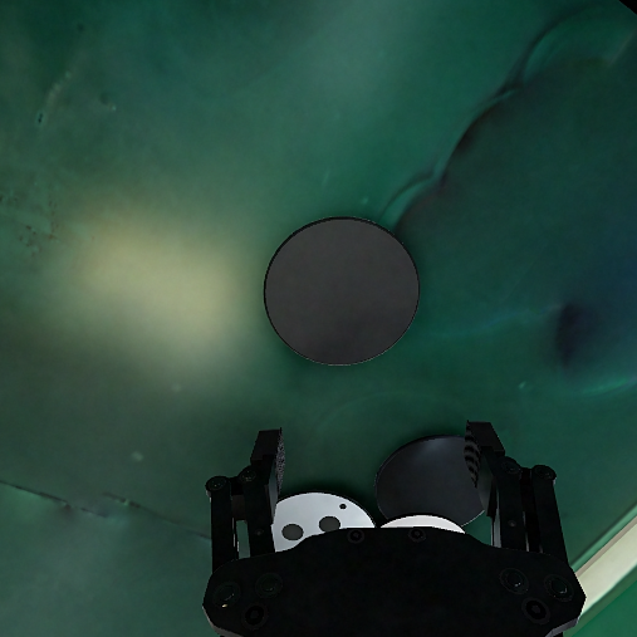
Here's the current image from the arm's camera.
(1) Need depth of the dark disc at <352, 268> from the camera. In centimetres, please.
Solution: Approximately 17.6 cm.
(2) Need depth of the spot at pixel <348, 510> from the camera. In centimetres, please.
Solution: Approximately 22.2 cm.
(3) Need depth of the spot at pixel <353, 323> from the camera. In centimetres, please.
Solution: Approximately 18.6 cm.
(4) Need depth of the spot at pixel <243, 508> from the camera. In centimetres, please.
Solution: Approximately 14.9 cm.
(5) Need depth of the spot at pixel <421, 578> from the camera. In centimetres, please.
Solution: Approximately 10.8 cm.
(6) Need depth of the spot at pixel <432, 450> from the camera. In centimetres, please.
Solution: Approximately 21.2 cm.
